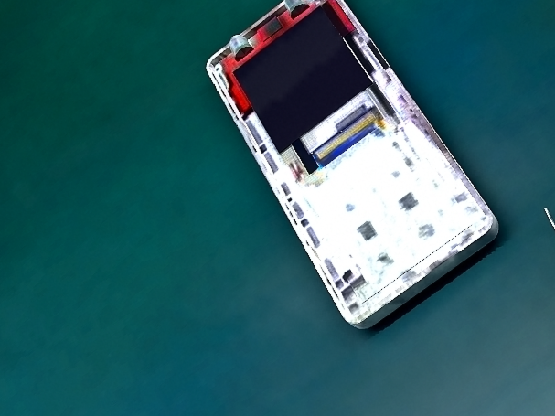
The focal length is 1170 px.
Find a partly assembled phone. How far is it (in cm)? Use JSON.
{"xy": [346, 100], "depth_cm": 41.0}
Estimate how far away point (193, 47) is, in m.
0.465
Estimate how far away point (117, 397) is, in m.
0.410
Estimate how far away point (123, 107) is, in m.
0.468
